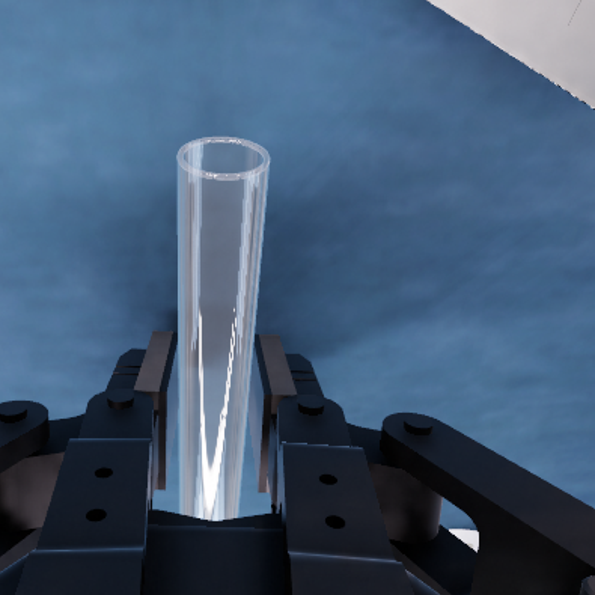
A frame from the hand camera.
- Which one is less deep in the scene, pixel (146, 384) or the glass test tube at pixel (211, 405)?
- pixel (146, 384)
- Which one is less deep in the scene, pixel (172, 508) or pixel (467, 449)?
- pixel (467, 449)
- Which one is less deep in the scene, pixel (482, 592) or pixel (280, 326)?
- pixel (482, 592)
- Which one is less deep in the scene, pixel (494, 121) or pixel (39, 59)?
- pixel (39, 59)
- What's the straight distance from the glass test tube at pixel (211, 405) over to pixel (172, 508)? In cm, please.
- 8 centimetres
